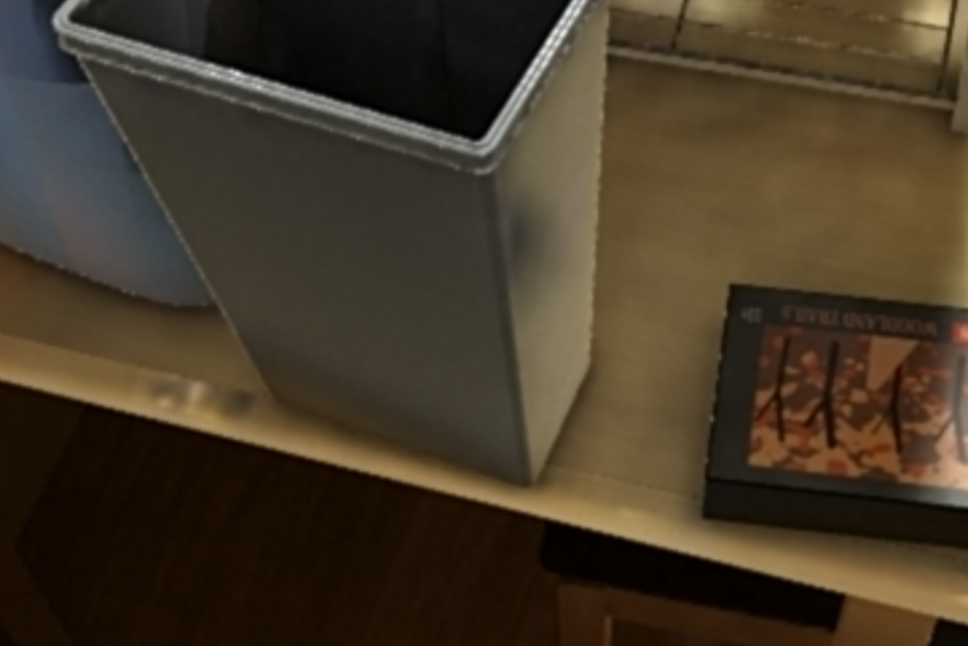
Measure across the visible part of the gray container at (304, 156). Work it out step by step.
Actual span ~ 27.3 cm
Edge pixels: (91, 82), (595, 219)
Span in pixels = sqrt((595 - 91)**2 + (219 - 82)**2) = 522 px
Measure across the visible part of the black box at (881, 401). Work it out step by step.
Actual span ~ 15.1 cm
Edge pixels: (866, 538), (893, 300)
Span in pixels = sqrt((893 - 866)**2 + (538 - 300)**2) = 240 px
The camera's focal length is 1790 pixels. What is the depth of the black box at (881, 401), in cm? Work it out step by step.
Depth = focal length * actual span / span in pixels = 1790 * 15.1 / 240 = 112.6 cm
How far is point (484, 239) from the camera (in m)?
0.85
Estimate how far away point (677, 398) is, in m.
1.14
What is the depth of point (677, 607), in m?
1.44
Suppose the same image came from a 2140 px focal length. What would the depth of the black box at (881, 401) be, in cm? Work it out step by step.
Depth = focal length * actual span / span in pixels = 2140 * 15.1 / 240 = 134.6 cm
